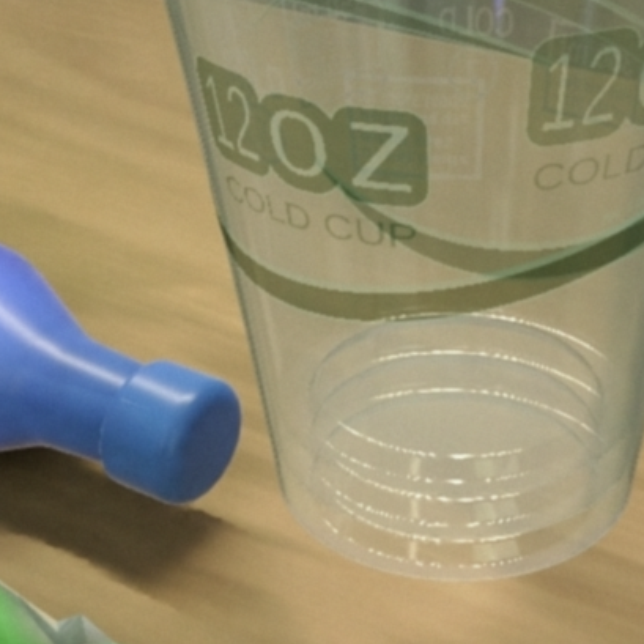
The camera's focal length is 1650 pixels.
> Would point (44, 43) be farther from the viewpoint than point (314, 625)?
Yes
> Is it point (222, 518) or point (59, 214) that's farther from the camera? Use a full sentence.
In terms of distance to the camera, between point (222, 518) and point (59, 214) the larger belongs to point (59, 214).
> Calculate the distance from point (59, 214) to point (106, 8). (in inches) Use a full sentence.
The distance separating point (59, 214) and point (106, 8) is roughly 5.2 inches.
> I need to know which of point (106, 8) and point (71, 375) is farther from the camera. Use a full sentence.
Between point (71, 375) and point (106, 8), the one that lies farther from the camera is point (106, 8).
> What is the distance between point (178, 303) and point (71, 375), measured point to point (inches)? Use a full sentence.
Measured in 3D, the distance from point (178, 303) to point (71, 375) is 2.7 inches.
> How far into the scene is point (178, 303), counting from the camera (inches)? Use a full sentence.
Looking through the camera, point (178, 303) is about 11.8 inches away.
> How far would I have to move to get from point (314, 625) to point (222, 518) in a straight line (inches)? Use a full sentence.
The real-world distance between point (314, 625) and point (222, 518) is approximately 1.1 inches.
